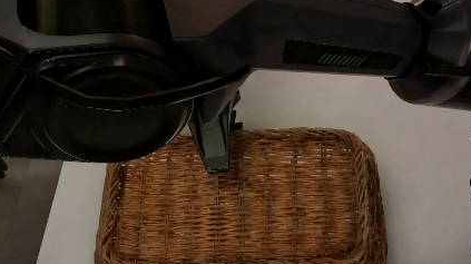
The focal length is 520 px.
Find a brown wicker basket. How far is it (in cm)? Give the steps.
Pixel: (368, 233)
Edge pixels: (99, 219), (384, 219)
Size in the image = 384 − 99 = 285 px
Real size ≈ 28.1 cm
Distance from the camera = focal length × real size ÷ size in the image = 520 × 28.1 ÷ 285 = 51.3 cm
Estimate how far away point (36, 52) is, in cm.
17.0
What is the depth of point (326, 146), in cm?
51.2
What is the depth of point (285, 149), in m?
0.52
